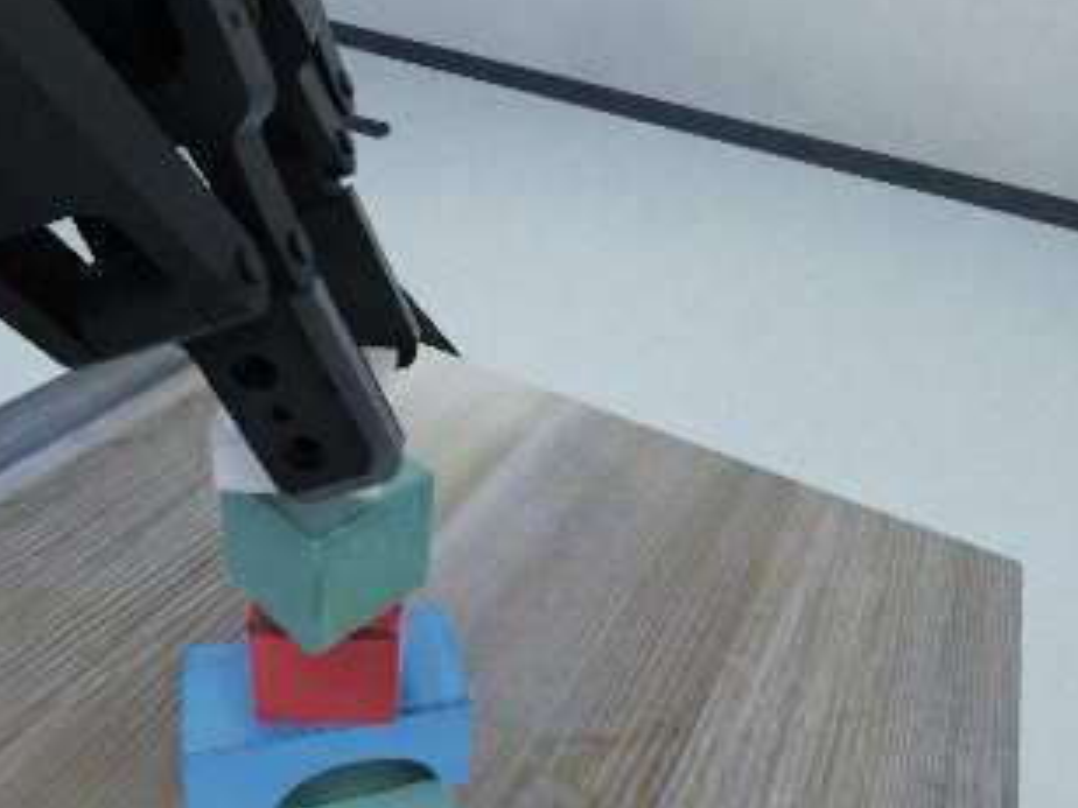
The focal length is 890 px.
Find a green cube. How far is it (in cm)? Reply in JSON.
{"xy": [309, 578], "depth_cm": 15.7}
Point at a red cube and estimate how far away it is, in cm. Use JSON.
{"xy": [288, 690], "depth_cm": 18.2}
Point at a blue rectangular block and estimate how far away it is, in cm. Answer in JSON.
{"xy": [435, 715], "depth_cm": 19.8}
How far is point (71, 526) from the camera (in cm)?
35.2
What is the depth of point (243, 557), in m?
0.172
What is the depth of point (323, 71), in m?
0.172
